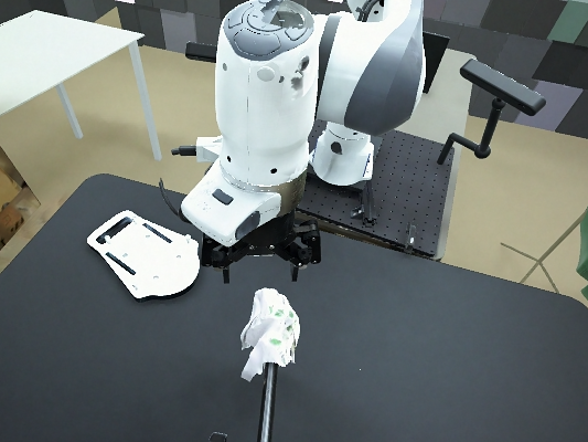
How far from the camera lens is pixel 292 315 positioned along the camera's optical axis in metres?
0.614

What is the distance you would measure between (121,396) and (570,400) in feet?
2.836

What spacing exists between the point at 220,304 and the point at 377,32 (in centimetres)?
66.1

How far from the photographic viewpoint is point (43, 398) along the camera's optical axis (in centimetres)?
71.3

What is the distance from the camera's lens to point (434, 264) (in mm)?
997

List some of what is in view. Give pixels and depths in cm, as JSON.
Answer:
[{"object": "white cloth", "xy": [277, 311], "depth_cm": 59.5}]

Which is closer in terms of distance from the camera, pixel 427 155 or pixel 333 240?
pixel 333 240

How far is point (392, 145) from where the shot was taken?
1.289m

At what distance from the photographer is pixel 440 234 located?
3.533 ft

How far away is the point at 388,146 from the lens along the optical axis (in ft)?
4.210

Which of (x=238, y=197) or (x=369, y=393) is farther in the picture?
(x=369, y=393)

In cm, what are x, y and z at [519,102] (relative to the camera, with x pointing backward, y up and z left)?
(-76.2, 21.9, -41.5)

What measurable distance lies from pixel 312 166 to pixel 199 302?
49.5 centimetres

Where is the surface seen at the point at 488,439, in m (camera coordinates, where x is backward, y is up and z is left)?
(-0.749, -0.397, -0.353)

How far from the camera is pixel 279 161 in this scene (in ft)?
1.157

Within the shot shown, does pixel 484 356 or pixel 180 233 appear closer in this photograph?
pixel 484 356

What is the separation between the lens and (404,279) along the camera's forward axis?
37.83 inches

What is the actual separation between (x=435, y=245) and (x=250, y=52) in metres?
0.863
